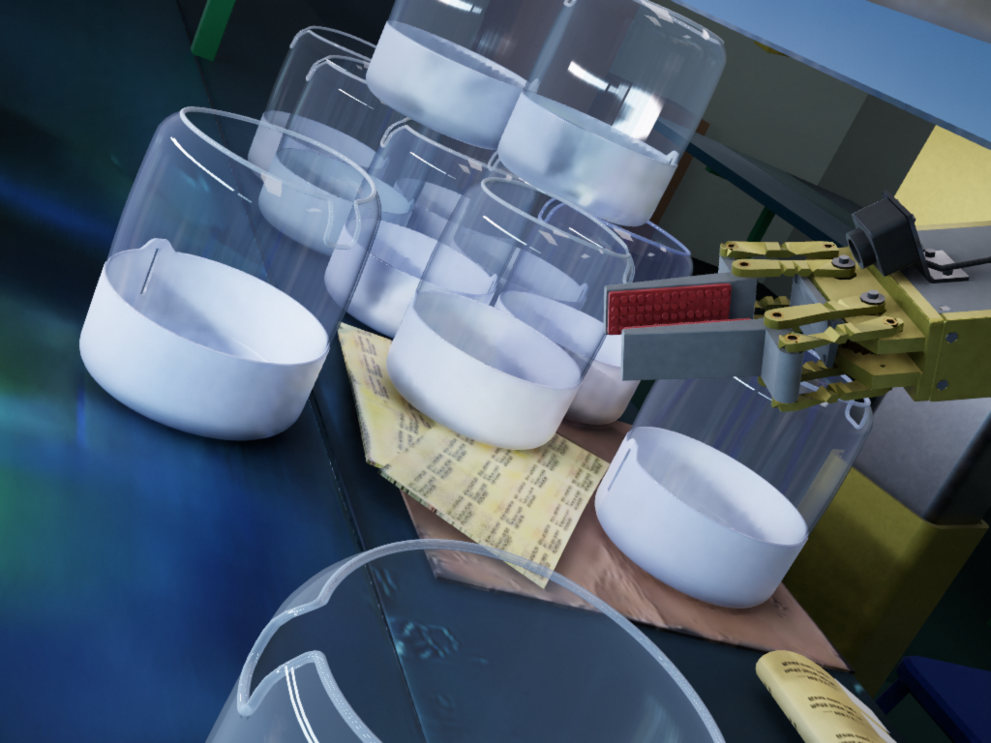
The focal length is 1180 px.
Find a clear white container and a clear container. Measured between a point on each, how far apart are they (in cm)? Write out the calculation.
Clear white container: at (206, 201), depth ≈ 77.5 cm
Clear container: at (578, 93), depth ≈ 110.5 cm
Gap across the image ≈ 30.6 cm
Depth gap = 110.5 - 77.5 = 33.0 cm
Total distance = √(gap across the image² + depth gap²) = √(30.6² + 33.0²) = 45.0 cm
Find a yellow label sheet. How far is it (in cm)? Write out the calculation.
Position in the image: (467, 490)
Edge pixels: (421, 436), (578, 520)
Span in the image = √((578 - 421)² + (520 - 436)²) = 178 px
Actual span ≈ 14.9 cm
Depth = focal length · actual span / span in the image = 1180 · 14.9 / 178 = 98.8 cm
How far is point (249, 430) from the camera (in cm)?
85.2
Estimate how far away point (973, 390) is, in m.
0.500
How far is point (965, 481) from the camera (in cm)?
117.0
